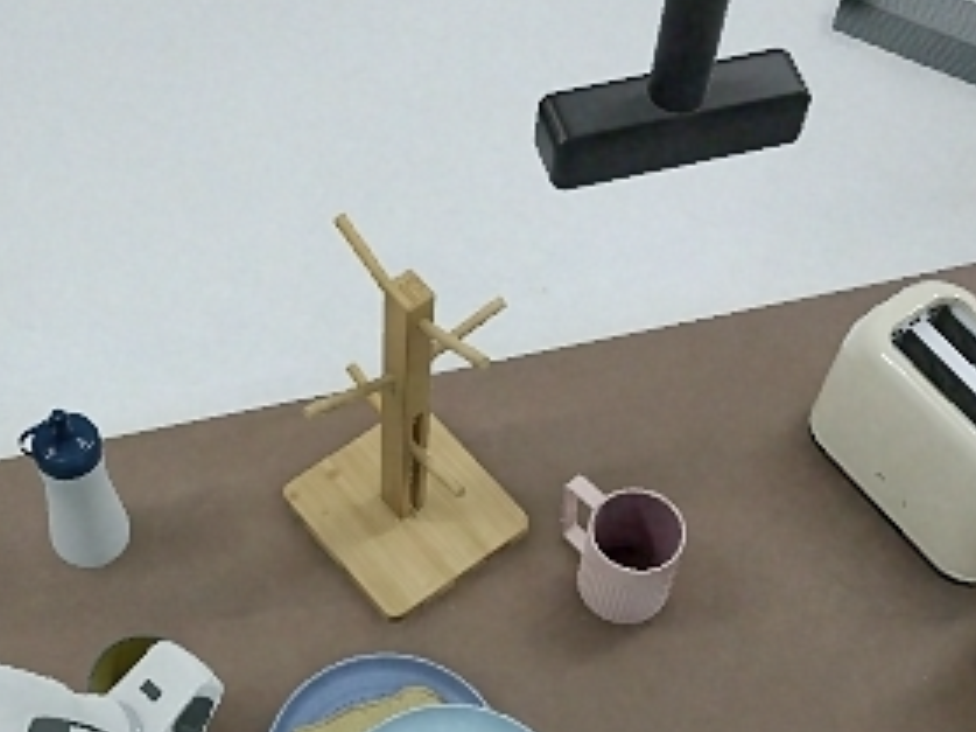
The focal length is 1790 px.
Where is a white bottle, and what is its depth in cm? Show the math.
Position in the image: (96, 509)
Edge pixels: (49, 522), (121, 506)
Span in the image = √((121 - 49)² + (522 - 506)²) = 74 px
Physical span ≈ 6.2 cm
Depth = focal length · physical span / span in the image = 1790 · 6.2 / 74 = 150.0 cm
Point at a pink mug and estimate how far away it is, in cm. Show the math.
Position in the image: (620, 548)
Edge pixels: (603, 619), (629, 490)
Span in the image = √((629 - 603)² + (619 - 490)²) = 132 px
Physical span ≈ 11.4 cm
Depth = focal length · physical span / span in the image = 1790 · 11.4 / 132 = 154.6 cm
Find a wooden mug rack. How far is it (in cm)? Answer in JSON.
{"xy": [428, 530], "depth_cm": 157.6}
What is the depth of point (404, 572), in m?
1.555
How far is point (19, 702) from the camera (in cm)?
105.6
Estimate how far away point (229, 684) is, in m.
1.515
